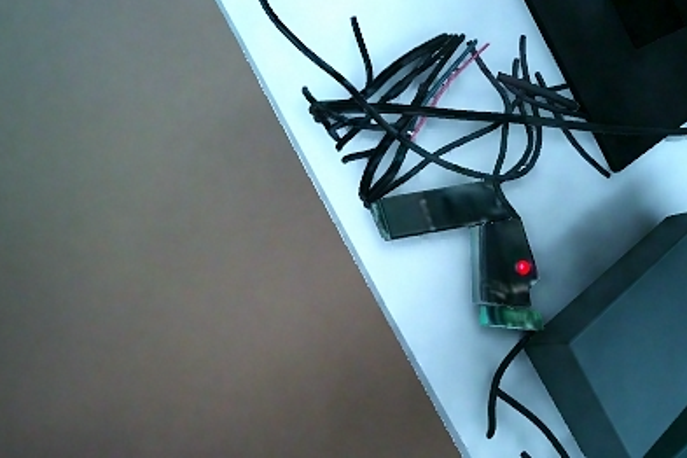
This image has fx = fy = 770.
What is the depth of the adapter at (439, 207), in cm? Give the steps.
Physical size ~ 2.9 cm
Endpoints: (436, 189), (443, 230)
Size in the image = sqrt((443 - 436)**2 + (230 - 189)**2) = 42 px
Depth = focal length * physical size / size in the image = 770 * 2.9 / 42 = 53.2 cm
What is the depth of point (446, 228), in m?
0.534
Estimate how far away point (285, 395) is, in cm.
46.5
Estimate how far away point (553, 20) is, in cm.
62.7
